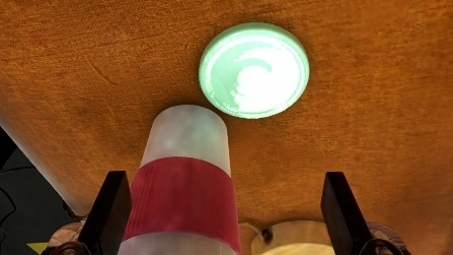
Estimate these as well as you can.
Input: How much jaw opening does the green jar lid at <254, 83> require? No need to be exact.
Output: The green jar lid at <254, 83>: about 8 cm.
